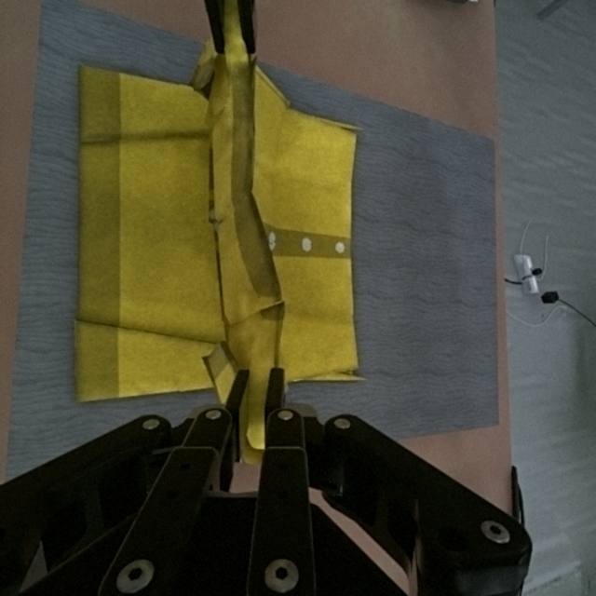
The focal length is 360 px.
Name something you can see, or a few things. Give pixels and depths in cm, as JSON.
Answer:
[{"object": "yellow shirt", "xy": [188, 250], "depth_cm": 29.0}]

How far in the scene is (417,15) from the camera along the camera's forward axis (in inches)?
21.20

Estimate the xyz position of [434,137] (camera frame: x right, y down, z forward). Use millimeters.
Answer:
(159, -187, 414)

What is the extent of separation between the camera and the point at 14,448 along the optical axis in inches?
9.48

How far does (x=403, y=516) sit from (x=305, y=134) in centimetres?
31.5

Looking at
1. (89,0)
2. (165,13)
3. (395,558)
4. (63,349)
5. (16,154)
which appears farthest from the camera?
(165,13)

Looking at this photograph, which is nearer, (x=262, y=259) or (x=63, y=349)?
(x=262, y=259)

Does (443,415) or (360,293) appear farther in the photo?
(443,415)

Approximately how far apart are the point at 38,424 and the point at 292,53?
47.6 centimetres

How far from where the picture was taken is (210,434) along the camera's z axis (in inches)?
4.22

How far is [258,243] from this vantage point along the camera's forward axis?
7.60 inches

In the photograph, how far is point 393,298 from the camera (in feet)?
1.240

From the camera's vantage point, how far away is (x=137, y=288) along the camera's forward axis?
27.3 cm

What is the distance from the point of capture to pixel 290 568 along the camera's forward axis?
0.063 metres

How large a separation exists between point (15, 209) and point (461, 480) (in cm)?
64.1

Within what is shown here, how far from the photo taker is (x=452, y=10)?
1.869 ft

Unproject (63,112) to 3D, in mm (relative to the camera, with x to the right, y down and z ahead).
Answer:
(-173, -137, 263)

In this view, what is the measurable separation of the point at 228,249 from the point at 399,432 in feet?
0.882
